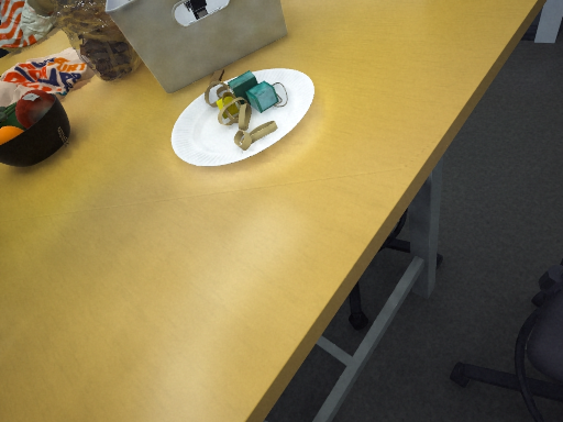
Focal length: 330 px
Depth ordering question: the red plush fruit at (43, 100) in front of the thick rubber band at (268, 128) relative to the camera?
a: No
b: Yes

a: No

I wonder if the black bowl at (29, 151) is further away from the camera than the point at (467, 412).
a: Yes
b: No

b: No

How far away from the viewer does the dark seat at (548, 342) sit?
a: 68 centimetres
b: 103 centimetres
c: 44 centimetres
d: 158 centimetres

c: 44 centimetres

